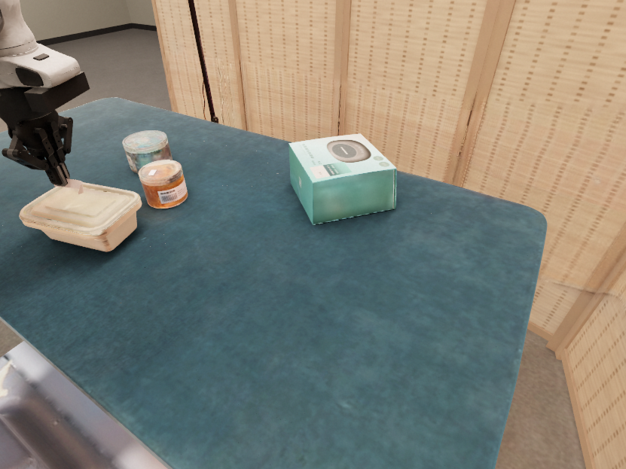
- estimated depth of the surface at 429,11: 108.7 cm
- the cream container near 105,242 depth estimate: 61.7 cm
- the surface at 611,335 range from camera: 103.9 cm
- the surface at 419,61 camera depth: 117.8 cm
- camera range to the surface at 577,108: 96.4 cm
